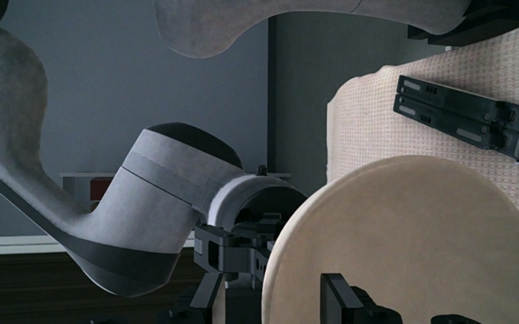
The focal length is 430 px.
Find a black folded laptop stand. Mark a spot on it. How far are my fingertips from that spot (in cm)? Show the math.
Where the fingertips would meet: pixel (273, 305), depth ≈ 15.2 cm
Black folded laptop stand: pixel (459, 113), depth ≈ 55.9 cm
Ahead = object depth - fingertip depth = 55.9 - 15.2 = 40.7 cm
Right of the fingertips ≈ 25.4 cm
Down from the fingertips ≈ -11.4 cm
Distance = √(ahead² + right² + down²) = √(40.7² + 25.4² + (-11.4)²) = 49.3 cm
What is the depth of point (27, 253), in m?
1.295
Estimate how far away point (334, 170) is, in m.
0.988
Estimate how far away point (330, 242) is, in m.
0.206
